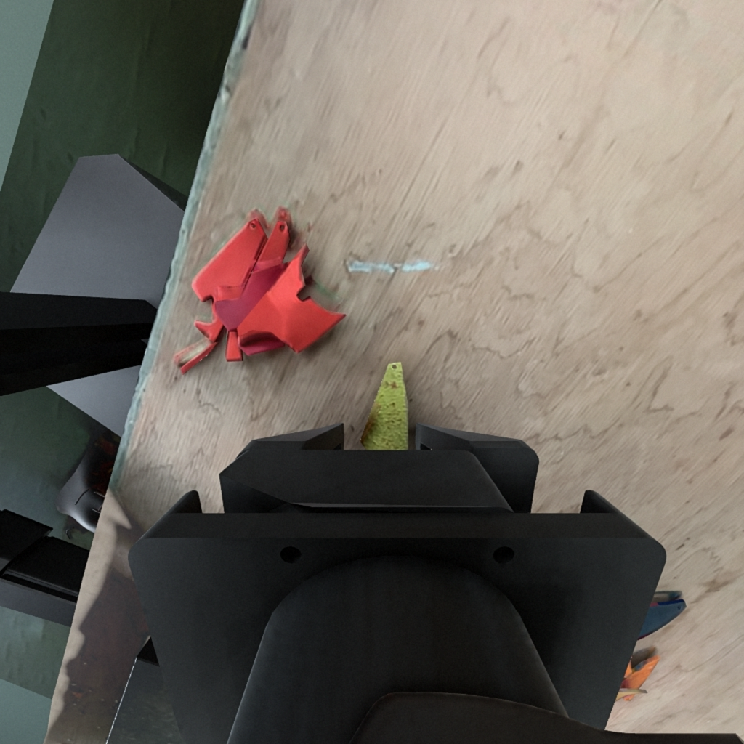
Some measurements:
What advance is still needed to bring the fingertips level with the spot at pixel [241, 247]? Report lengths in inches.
~0.2 in
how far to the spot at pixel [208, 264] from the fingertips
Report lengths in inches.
~5.2 in
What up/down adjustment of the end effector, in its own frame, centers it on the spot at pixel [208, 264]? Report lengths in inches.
up 3.8 in
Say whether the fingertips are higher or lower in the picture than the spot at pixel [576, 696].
higher
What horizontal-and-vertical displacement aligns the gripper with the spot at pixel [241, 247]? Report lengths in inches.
left 2.9 in, up 4.1 in
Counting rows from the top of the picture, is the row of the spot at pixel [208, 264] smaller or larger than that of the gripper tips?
smaller
